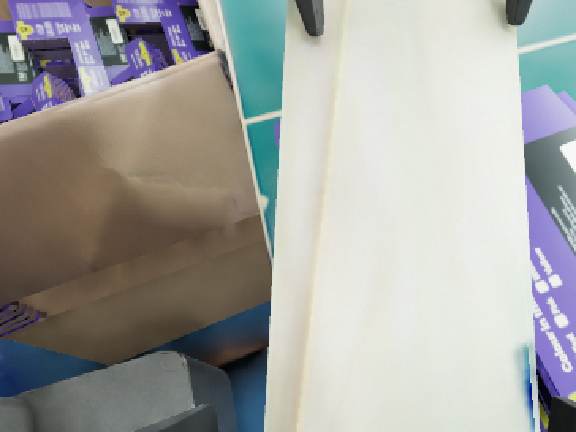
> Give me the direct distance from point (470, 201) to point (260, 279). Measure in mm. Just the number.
882
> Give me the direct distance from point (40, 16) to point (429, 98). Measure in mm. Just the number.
803
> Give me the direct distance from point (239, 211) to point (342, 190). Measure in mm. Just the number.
496
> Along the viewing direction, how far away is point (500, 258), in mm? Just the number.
95
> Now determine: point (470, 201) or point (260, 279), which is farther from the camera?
point (260, 279)
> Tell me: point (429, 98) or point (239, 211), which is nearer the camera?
point (429, 98)
